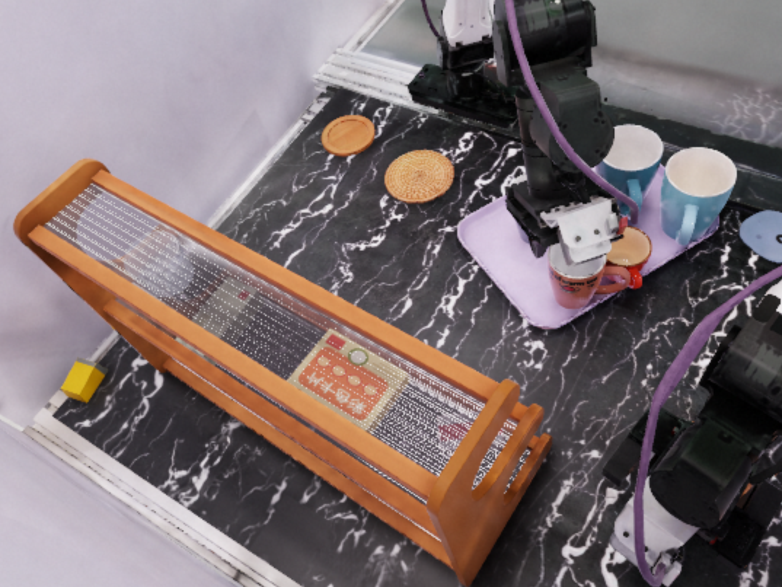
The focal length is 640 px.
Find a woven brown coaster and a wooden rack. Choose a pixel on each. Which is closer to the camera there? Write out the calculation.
Woven brown coaster: at (415, 185), depth ≈ 98.4 cm
Wooden rack: at (370, 420), depth ≈ 47.5 cm
Depths: 47.5 < 98.4
Closer to the camera: wooden rack
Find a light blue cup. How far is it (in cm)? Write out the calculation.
Pixel: (686, 219)
Edge pixels: (673, 238), (711, 148)
Apparent size = sqrt((711 - 673)^2 + (238 - 148)^2) = 98 px
Real size ≈ 12.2 cm
Depth = focal length * real size / apparent size = 640 * 12.2 / 98 = 79.7 cm
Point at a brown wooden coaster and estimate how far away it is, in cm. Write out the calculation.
Pixel: (347, 130)
Edge pixels: (321, 135), (373, 135)
Apparent size = 373 - 321 = 52 px
Real size ≈ 8.9 cm
Depth = focal length * real size / apparent size = 640 * 8.9 / 52 = 109.5 cm
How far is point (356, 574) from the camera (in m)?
0.700
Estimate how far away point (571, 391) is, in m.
0.778
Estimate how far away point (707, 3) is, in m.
1.127
